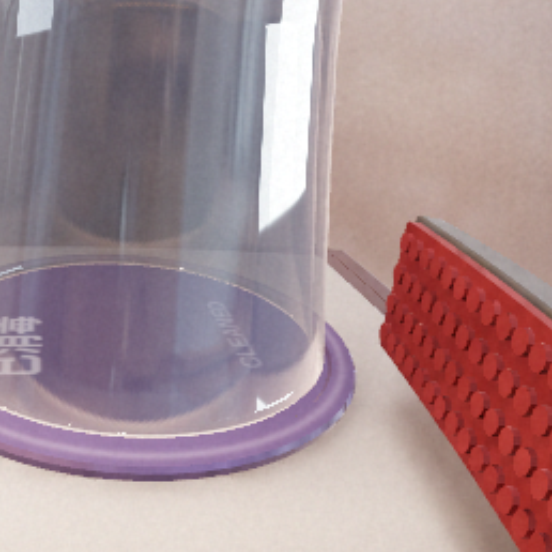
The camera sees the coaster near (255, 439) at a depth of 92 millimetres.
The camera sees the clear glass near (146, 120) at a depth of 77 millimetres.
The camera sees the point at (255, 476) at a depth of 88 millimetres.
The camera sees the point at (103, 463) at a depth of 79 millimetres.
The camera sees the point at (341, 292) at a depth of 169 millimetres.
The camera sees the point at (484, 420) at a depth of 70 millimetres.
